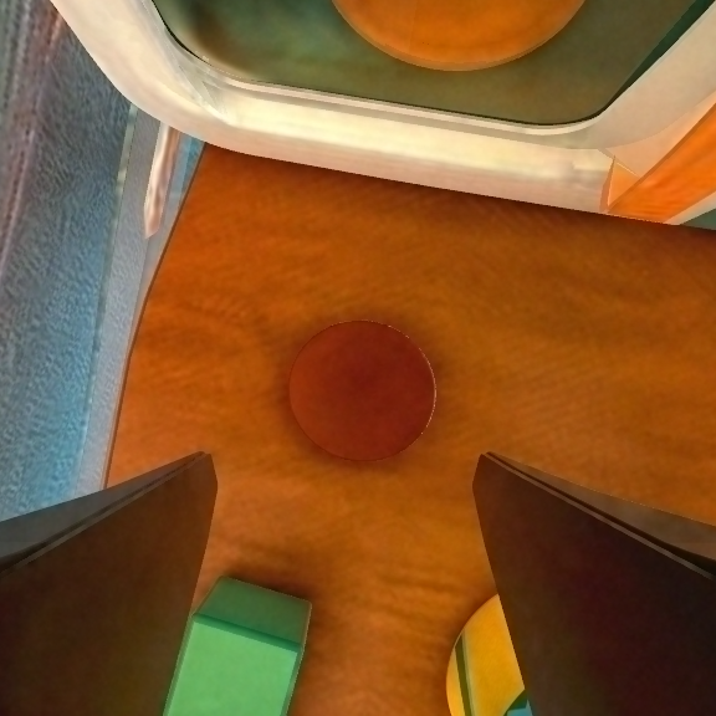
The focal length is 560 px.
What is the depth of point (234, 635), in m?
0.143
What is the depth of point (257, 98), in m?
0.151
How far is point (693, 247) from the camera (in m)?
0.176
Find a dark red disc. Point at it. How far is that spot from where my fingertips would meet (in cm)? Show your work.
Where the fingertips would meet: pixel (345, 467), depth ≈ 11.9 cm
Dark red disc: pixel (377, 368), depth ≈ 16.0 cm
Forward = object depth - fingertip depth = 16.0 - 11.9 = 4.1 cm
Right of the fingertips ≈ 1.0 cm
Down from the fingertips ≈ -2.0 cm
Total distance = sqrt(forward^2 + right^2 + down^2) = sqrt(4.1^2 + 1.0^2 + (-2.0)^2) = 4.7 cm
